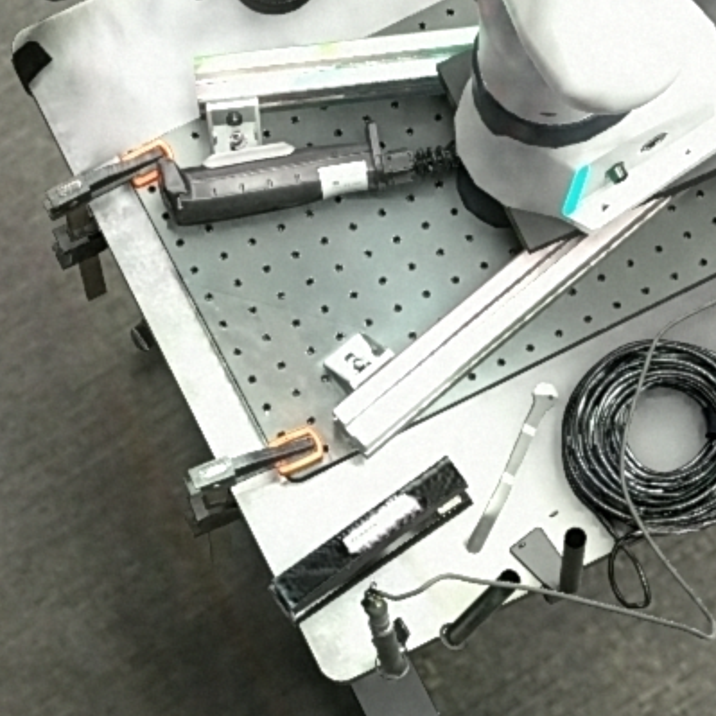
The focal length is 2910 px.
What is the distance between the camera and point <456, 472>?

Maybe 2.19 m.

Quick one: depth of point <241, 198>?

It's 2.27 m away.

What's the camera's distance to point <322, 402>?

The camera is 2.25 m from point <322, 402>.

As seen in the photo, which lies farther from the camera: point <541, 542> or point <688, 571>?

Point <688, 571> is more distant.

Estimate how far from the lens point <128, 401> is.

3.09 m from the camera.

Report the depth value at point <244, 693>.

Roughly 2.99 m.

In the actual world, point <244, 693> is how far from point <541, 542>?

roughly 0.83 m

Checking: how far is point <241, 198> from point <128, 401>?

~0.85 m

